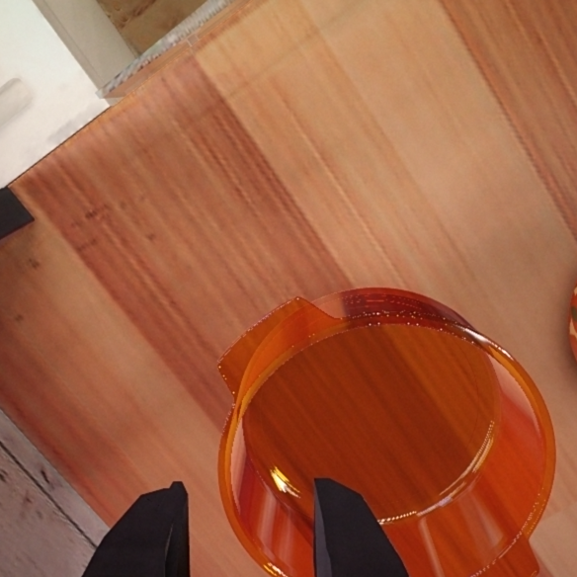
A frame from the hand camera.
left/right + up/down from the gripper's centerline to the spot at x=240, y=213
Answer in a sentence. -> Move 0.6 cm left and 6.6 cm up.
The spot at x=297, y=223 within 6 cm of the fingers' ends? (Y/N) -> N
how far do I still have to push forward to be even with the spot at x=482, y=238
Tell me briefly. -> Close to 5.2 cm.
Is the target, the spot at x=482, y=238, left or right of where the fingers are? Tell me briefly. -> Should be right.
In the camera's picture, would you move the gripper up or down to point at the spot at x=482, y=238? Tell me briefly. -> Up, in the camera frame.
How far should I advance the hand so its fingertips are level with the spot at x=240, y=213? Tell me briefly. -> 5.2 cm more.
